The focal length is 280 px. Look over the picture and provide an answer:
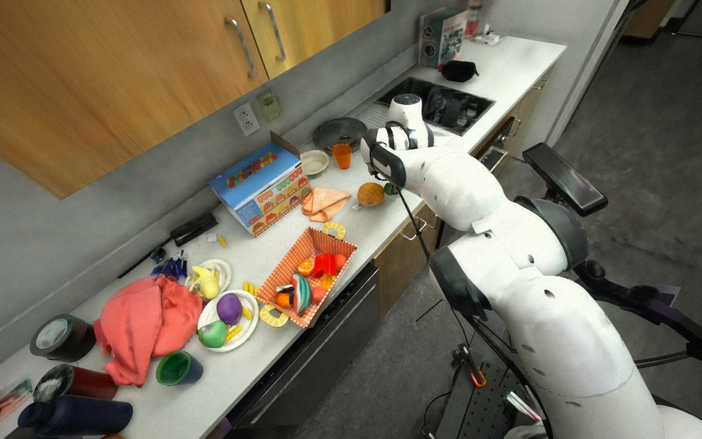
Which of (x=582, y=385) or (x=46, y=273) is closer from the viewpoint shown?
(x=582, y=385)

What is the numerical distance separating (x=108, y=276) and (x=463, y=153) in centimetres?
116.3

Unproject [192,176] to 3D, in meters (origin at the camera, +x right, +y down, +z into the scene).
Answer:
(-0.572, -0.155, 0.998)

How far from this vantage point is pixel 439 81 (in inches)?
58.00

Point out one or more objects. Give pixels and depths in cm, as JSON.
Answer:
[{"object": "blue play food box", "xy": [273, 190], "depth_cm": 93.6}, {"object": "red checkered basket", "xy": [280, 272], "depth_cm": 81.3}, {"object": "red cloth", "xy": [127, 331], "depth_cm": 73.9}, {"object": "stuffed pineapple", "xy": [369, 189], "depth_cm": 95.9}, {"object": "dark blue bottle", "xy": [117, 414], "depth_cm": 66.8}, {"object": "yellow stuffed toy", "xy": [200, 280], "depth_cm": 84.5}]

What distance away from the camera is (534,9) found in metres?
1.568

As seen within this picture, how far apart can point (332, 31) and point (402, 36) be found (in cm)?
95.0

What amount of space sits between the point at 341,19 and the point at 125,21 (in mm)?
477

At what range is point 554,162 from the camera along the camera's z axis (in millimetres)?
522

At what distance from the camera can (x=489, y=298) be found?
1.204ft

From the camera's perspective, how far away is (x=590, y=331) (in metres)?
0.289

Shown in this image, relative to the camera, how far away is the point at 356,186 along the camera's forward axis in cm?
109.0

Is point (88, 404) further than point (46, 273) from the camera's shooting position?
No

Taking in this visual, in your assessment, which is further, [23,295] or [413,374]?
[413,374]

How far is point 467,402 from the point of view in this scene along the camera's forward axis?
2.392ft

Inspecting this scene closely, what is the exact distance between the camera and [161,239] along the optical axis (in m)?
1.014

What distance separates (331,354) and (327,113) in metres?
1.056

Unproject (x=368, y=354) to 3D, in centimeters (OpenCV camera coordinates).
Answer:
(9.7, 75.0, 152.7)
